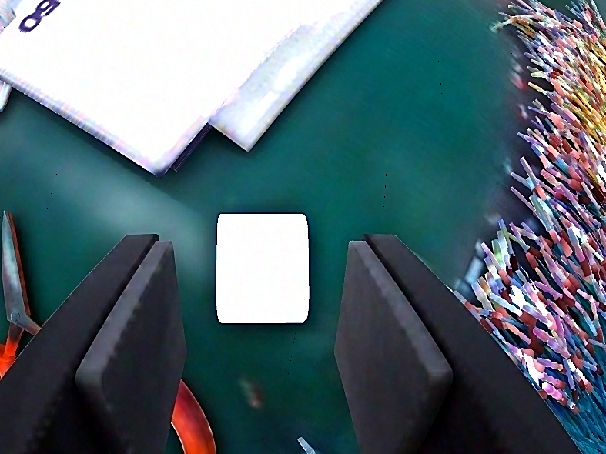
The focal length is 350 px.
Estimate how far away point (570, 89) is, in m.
0.096
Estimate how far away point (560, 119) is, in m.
0.094
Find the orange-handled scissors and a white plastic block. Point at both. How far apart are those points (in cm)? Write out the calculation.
Orange-handled scissors: pixel (195, 432), depth: about 9.3 cm
White plastic block: pixel (245, 260), depth: about 8.6 cm
Offset in the image plane: about 5.2 cm
Depth offset = 9.3 - 8.6 = 0.7 cm
Straight-line distance = sqrt(offset in the image plane^2 + depth offset^2) = sqrt(5.2^2 + 0.7^2) = 5.2 cm
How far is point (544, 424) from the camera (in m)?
0.022
